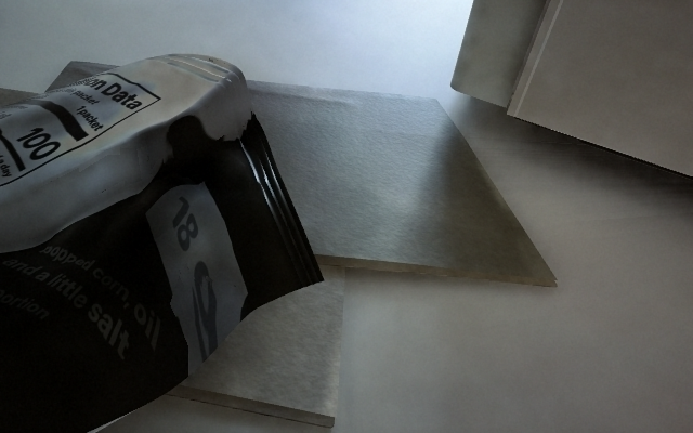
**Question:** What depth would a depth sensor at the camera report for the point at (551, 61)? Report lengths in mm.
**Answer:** 197 millimetres

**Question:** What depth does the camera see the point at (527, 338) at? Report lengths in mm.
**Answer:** 152 millimetres

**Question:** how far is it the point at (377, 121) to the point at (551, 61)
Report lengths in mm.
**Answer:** 69 millimetres

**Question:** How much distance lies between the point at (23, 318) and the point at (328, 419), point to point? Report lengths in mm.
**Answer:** 68 millimetres

